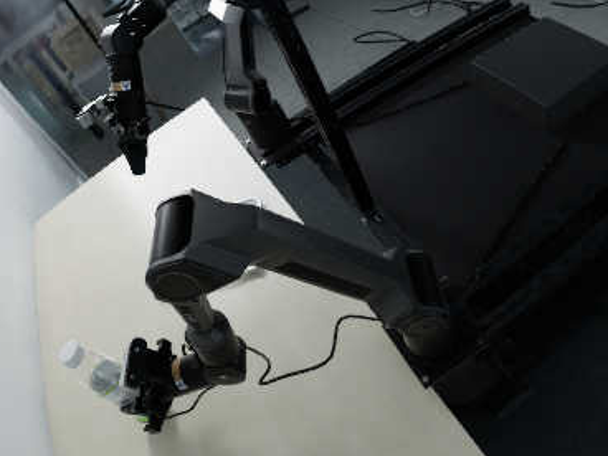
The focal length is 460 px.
Depth-wise, of point 233,311 and point 159,133, the nearer is point 233,311.
Point 171,215 appears at a camera distance of 435 mm.
Comparing how far point 5,374 and point 103,232 are from the camera, the farther is point 103,232.
Point 565,96 is at a depth of 769 mm.
Point 285,308 sits 806 mm from the camera.
The estimated distance from point 103,232 to point 565,96 is 1140 mm.
